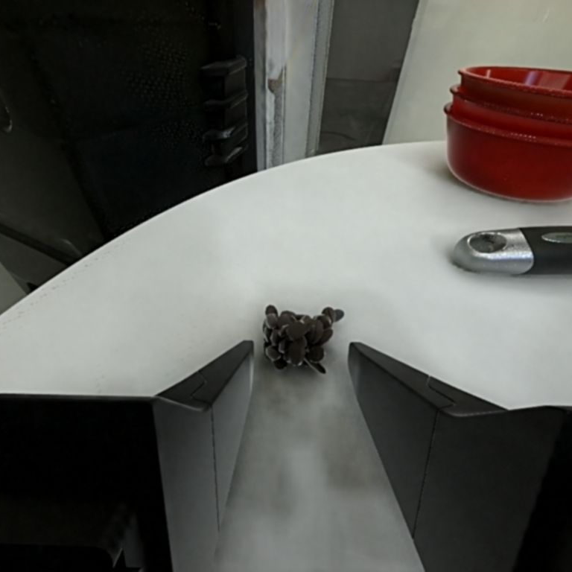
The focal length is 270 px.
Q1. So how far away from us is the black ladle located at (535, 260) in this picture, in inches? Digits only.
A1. 6.2

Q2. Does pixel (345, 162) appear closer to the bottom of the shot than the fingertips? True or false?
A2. False.

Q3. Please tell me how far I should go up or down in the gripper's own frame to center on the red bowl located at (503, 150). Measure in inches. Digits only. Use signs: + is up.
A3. 4.0

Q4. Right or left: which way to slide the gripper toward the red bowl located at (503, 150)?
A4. right

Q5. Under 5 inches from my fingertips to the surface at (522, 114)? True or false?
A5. False.

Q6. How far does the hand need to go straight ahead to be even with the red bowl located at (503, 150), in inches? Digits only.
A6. 5.5

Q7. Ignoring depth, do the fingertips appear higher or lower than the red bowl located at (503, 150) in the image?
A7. Lower.

